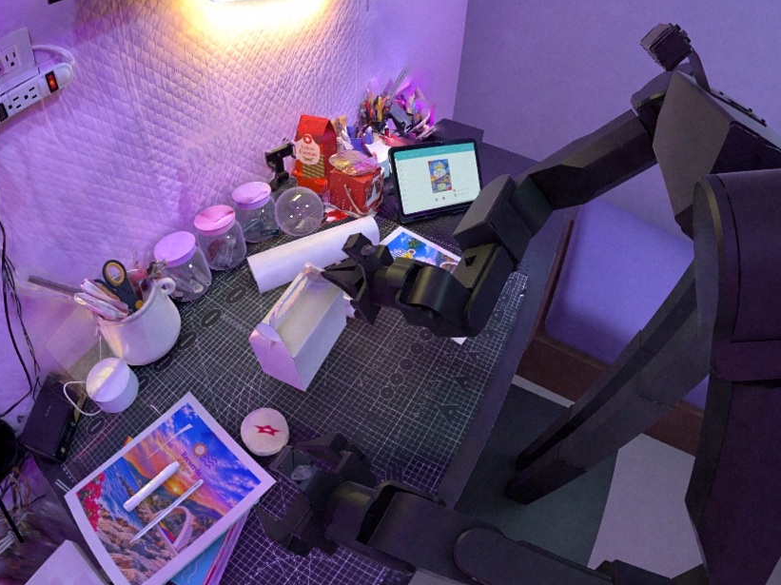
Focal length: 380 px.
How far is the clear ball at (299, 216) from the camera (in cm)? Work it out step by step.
Real span ≈ 11.5 cm
Edge pixels: (299, 186), (299, 235)
Apparent span = 235 − 186 = 49 px
Distance from the camera = focal length × real span / apparent span = 380 × 11.5 / 49 = 89.2 cm
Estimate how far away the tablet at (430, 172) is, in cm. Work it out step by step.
Real span ≈ 18.9 cm
Edge pixels: (426, 142), (436, 214)
Apparent span = √((436 − 426)² + (214 − 142)²) = 73 px
Distance from the camera = focal length × real span / apparent span = 380 × 18.9 / 73 = 98.4 cm
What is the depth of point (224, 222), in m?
0.751
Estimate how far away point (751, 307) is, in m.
0.134
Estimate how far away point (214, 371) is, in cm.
62.2
